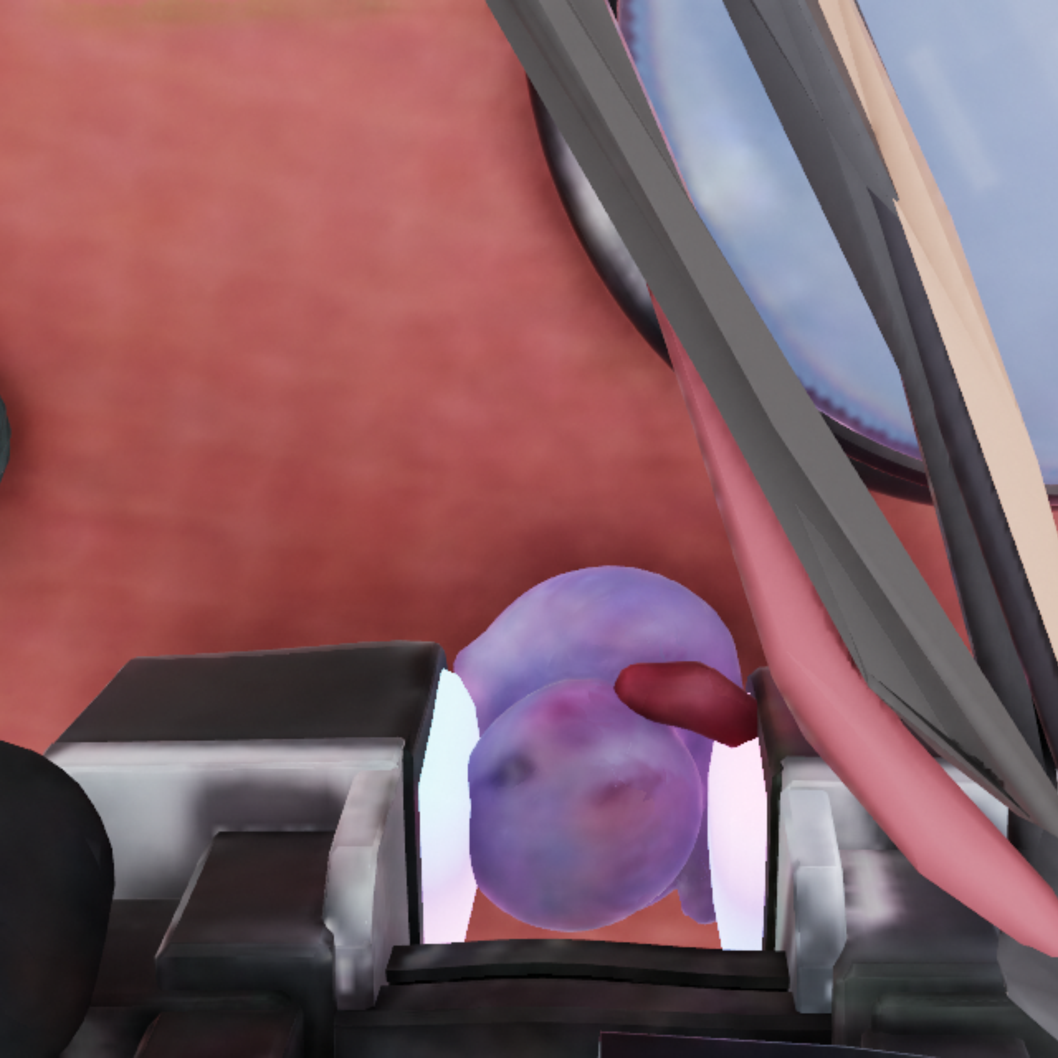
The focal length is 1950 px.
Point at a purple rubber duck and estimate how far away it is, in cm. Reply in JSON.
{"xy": [594, 744], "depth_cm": 14.9}
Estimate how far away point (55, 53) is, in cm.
17.3
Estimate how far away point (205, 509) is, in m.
0.186
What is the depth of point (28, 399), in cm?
18.3
